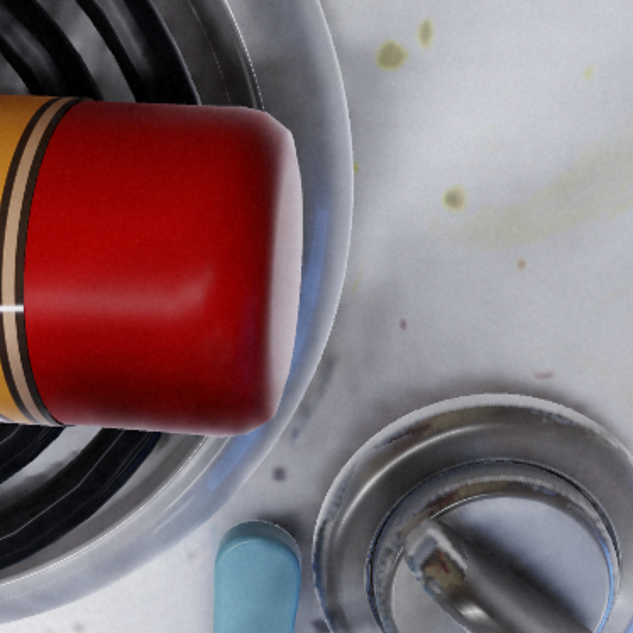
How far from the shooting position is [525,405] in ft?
0.467

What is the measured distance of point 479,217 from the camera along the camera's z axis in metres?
0.137

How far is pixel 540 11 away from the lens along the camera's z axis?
0.423ft

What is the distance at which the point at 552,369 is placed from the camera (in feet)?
0.475

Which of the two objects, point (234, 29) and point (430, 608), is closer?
point (234, 29)

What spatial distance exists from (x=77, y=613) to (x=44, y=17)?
9.5cm

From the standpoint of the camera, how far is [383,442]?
144mm

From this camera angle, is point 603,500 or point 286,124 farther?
point 603,500

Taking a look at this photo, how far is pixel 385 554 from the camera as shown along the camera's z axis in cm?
14.3

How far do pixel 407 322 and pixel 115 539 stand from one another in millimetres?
53

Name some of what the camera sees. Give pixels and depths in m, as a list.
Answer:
- cylindrical container (17, 317): 0.082 m

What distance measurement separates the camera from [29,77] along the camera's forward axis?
111 mm

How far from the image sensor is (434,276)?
0.140 m

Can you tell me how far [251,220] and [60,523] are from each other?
0.215 ft

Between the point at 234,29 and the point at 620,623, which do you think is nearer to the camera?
the point at 234,29

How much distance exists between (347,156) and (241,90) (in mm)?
17

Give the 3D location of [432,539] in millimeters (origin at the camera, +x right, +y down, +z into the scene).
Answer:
(16, 31, 136)

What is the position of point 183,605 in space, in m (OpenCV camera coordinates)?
(-0.021, 0.046, 0.156)
